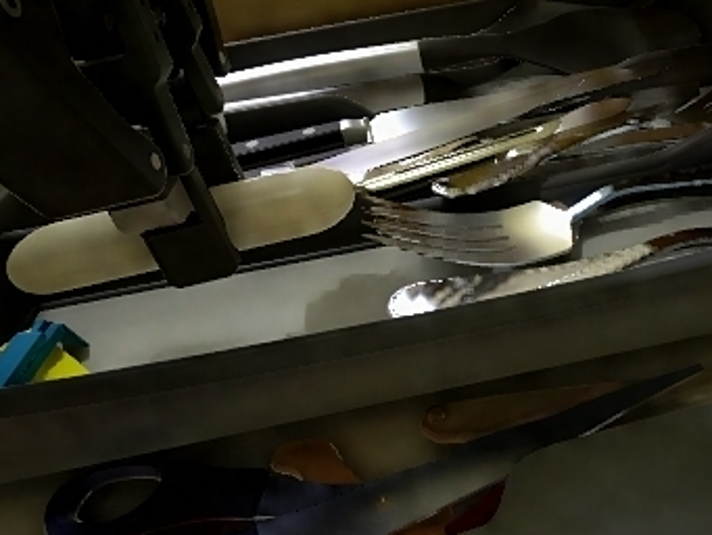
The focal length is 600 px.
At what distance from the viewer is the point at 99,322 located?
285 millimetres

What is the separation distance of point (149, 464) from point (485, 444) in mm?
107

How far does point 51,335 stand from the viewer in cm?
25.9

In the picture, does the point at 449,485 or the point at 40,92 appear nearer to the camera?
the point at 40,92

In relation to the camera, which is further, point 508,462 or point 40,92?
point 508,462

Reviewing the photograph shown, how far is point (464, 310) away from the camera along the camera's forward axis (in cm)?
17.2

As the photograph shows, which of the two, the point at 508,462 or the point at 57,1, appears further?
the point at 508,462

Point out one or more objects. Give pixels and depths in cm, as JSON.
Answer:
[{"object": "grey spatula", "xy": [681, 487], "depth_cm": 15.2}, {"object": "fork", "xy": [523, 235], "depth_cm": 25.3}]

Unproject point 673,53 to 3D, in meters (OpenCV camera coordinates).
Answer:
(0.196, -0.132, 0.334)

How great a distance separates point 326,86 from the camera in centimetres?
39.3

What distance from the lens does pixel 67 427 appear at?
210mm

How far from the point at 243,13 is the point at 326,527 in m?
0.390

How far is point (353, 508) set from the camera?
0.180 meters

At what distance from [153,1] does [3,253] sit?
165mm

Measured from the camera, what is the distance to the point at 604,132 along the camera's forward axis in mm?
281

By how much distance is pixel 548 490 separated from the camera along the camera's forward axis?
0.163 m

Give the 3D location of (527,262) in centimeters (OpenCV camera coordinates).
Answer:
(7.0, -0.2, 23.7)

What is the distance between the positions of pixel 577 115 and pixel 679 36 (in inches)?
5.04
